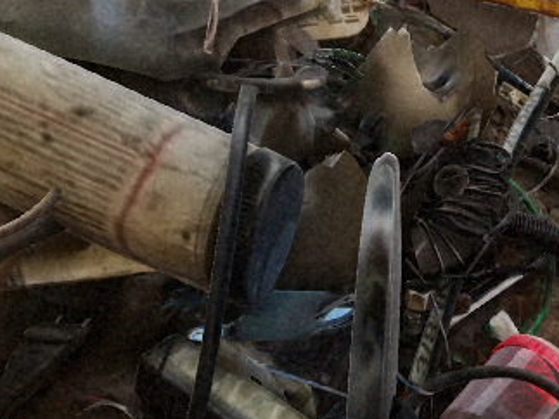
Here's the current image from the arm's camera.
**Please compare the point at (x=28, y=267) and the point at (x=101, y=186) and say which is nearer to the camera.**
Closer: the point at (x=101, y=186)

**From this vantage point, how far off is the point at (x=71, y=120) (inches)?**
Estimated at 6.2in.

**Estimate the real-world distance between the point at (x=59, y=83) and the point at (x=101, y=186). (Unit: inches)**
I get 1.5in.

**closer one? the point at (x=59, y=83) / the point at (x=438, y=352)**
The point at (x=59, y=83) is closest.

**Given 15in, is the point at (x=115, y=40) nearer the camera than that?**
yes

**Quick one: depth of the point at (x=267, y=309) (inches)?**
I'd estimate 8.0in.

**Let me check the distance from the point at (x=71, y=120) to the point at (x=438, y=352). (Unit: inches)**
Estimated: 7.3in.

